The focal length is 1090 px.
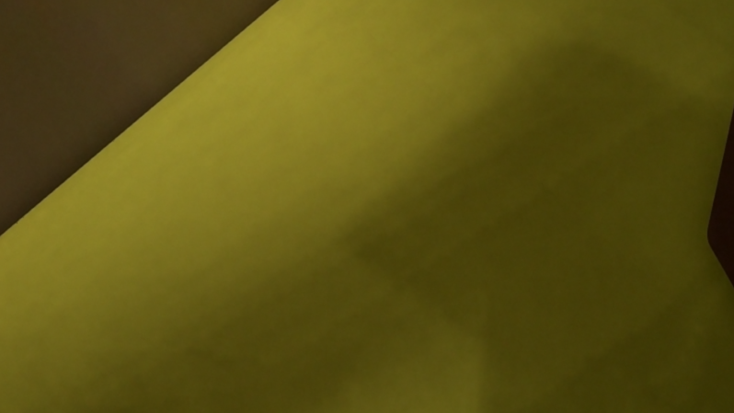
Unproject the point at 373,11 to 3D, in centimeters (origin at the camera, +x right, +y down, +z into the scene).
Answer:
(0.1, -2.2, 12.1)

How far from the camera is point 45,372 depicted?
0.105m

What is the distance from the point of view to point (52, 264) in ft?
0.357

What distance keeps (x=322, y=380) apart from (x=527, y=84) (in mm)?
39

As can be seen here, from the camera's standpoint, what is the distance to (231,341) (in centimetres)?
10.7

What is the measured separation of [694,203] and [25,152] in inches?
2.83

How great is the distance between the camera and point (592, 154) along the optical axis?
0.116 metres

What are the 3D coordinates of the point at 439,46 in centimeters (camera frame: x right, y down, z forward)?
(0.8, -1.7, 12.0)

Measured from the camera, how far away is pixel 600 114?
118 mm

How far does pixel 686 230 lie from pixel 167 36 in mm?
61

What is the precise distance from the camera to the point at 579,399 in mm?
106

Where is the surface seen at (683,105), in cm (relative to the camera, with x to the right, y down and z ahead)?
(3.4, -1.1, 11.9)

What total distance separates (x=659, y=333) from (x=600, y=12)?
0.037 m

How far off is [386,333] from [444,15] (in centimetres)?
3.7

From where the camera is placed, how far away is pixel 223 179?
0.370 ft

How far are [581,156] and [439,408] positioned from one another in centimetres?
3.1

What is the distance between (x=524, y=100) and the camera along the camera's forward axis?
0.118 m

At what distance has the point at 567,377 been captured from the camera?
0.351 ft
